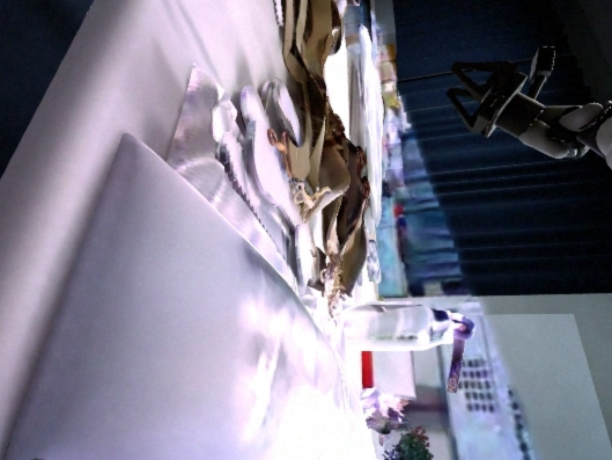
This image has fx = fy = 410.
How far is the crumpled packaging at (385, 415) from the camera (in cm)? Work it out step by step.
True size ≈ 11.2 cm
Edges: (385, 394), (385, 434)
Size in the image = 434 − 394 = 40 px
Depth = focal length × true size ÷ size in the image = 410 × 11.2 ÷ 40 = 114.8 cm
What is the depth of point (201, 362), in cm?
19.0
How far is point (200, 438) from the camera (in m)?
0.186
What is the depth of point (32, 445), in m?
0.145
